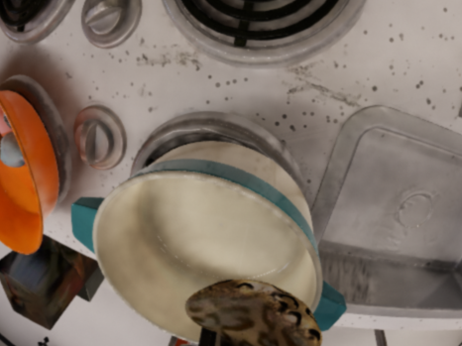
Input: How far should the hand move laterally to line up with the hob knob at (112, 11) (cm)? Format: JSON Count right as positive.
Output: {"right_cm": -9.7}
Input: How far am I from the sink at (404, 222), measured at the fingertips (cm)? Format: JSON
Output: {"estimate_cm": 22.3}
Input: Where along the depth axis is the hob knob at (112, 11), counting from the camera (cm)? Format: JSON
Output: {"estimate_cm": 14.4}
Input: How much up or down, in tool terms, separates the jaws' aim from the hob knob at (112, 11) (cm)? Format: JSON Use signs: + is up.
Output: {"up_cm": 13.9}
